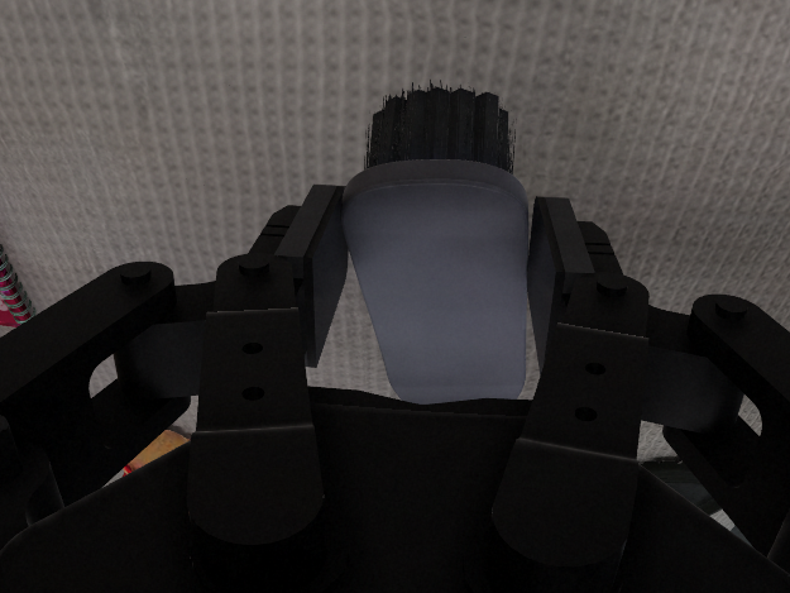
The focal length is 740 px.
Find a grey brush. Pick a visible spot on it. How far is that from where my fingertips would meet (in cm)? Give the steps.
Where the fingertips would meet: at (438, 243), depth ≈ 15.4 cm
Grey brush: at (403, 230), depth ≈ 15.0 cm
Forward = object depth − fingertip depth = 15.0 − 15.4 = -0.4 cm
Right of the fingertips ≈ -0.7 cm
Down from the fingertips ≈ -0.3 cm
Total distance = √(forward² + right² + down²) = √((-0.4)² + (-0.7)² + (-0.3)²) = 0.9 cm
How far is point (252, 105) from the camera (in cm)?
28.9
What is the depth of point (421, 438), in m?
0.080
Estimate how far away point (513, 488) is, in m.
0.062
